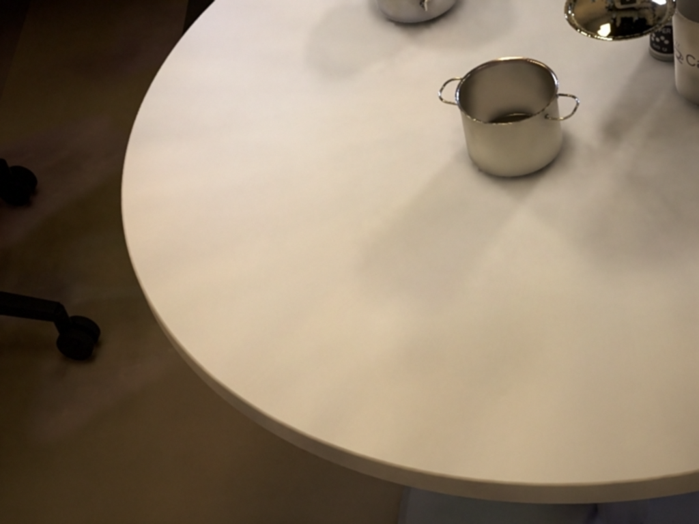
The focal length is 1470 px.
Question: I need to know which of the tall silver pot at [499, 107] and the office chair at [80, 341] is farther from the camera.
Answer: the office chair

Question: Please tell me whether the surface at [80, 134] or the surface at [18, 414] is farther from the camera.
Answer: the surface at [80, 134]

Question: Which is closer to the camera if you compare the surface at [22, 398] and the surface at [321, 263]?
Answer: the surface at [321, 263]

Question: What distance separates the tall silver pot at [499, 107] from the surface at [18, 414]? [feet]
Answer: 3.8 ft

